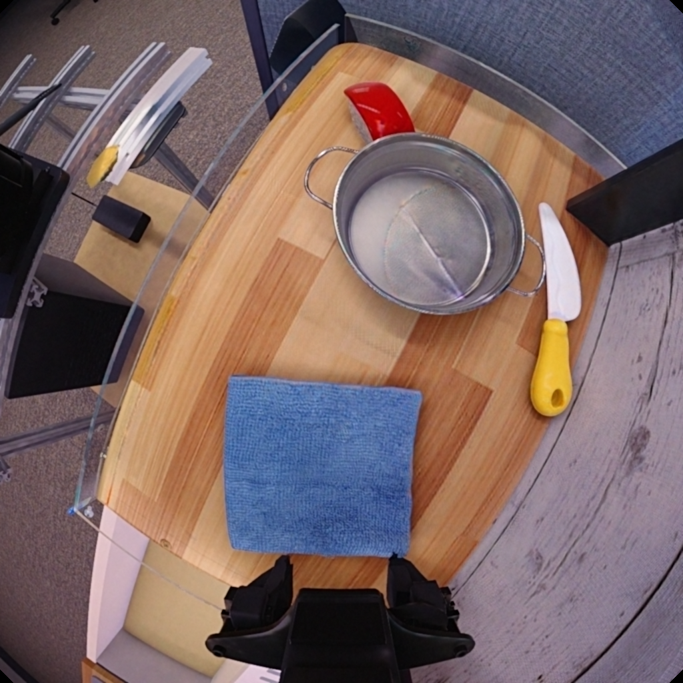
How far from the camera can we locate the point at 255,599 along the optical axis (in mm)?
97

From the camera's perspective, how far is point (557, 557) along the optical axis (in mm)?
107

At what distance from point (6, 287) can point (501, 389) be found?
0.371 metres

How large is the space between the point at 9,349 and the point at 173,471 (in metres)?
0.215

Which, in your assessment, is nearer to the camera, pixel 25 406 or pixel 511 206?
pixel 511 206

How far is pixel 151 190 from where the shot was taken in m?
0.536

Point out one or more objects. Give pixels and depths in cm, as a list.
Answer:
- silver metal pot (417,240): 17.2 cm
- toy knife (555,367): 15.7 cm
- towel (286,477): 16.0 cm

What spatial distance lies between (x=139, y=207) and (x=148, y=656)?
2.550ft

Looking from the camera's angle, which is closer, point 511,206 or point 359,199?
point 511,206

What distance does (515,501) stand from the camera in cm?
16.3

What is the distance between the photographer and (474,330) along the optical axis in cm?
17.2

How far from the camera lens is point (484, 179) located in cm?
15.3

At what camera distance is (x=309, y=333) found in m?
0.172

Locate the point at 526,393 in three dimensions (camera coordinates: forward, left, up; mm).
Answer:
(171, -110, -31)

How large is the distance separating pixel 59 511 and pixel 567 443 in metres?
1.318

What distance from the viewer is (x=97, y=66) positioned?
0.722 m

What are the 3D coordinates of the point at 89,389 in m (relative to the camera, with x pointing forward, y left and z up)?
(0.704, 0.693, -0.133)

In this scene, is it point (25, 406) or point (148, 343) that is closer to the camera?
point (148, 343)
